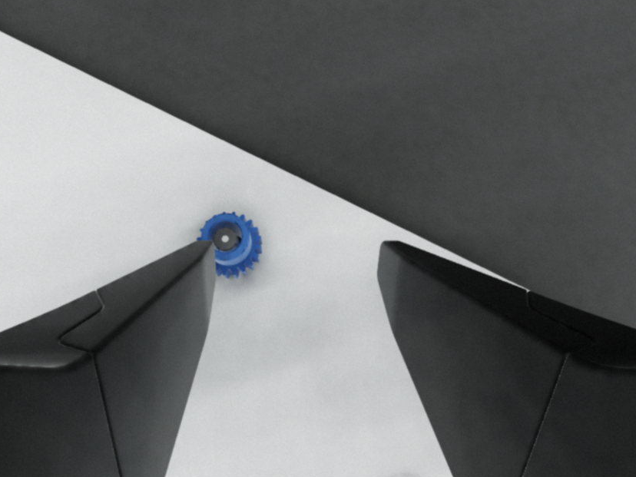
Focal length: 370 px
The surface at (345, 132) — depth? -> 15.7 cm
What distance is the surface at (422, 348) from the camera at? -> 7.2 cm
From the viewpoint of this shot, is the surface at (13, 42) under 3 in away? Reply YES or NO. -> NO
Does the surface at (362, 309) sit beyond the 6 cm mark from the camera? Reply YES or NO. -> YES
